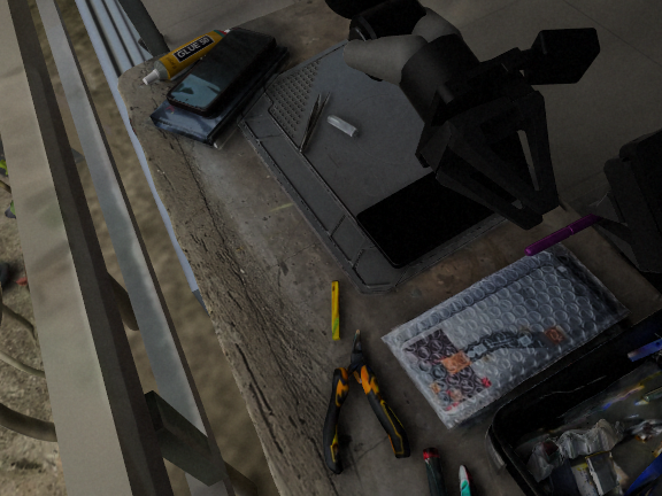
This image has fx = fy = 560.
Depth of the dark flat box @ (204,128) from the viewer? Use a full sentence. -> The estimated depth of the dark flat box @ (204,128) from the camera is 68.1 cm.
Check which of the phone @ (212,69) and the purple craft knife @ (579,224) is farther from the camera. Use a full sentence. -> Between the purple craft knife @ (579,224) and the phone @ (212,69), the one that lies farther from the camera is the phone.
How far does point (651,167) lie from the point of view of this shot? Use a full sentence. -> Measured from the camera, point (651,167) is 30.7 cm away.
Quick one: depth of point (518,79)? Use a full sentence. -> Seen from the camera, point (518,79) lies at a depth of 39.6 cm.
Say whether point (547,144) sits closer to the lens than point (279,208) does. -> yes
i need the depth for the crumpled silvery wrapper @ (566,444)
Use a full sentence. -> The camera sees the crumpled silvery wrapper @ (566,444) at a depth of 42.8 cm.
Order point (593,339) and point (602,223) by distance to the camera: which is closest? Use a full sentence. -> Comparing point (593,339) and point (602,223), the smaller distance from the camera belongs to point (602,223).
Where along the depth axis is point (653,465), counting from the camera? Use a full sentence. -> From the viewpoint of this photo, point (653,465) is 42.2 cm away.
